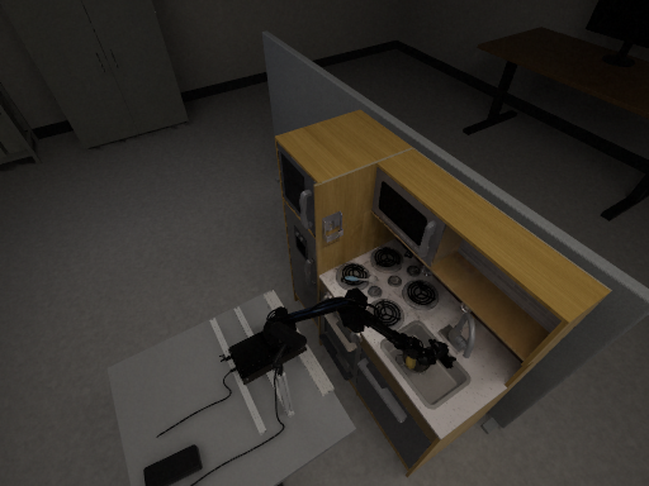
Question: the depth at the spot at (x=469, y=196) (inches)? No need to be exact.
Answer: 41 inches

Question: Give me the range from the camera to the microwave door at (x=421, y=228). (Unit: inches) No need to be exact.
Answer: 44 inches

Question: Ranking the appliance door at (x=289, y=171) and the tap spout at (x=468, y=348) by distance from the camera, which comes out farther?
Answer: the appliance door

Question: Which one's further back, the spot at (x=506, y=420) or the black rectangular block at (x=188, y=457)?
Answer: the spot at (x=506, y=420)

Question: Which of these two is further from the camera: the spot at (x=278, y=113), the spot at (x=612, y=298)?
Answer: the spot at (x=278, y=113)

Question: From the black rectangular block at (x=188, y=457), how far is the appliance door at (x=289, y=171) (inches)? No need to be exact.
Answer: 36 inches

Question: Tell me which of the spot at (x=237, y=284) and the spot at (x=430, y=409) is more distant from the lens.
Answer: the spot at (x=237, y=284)

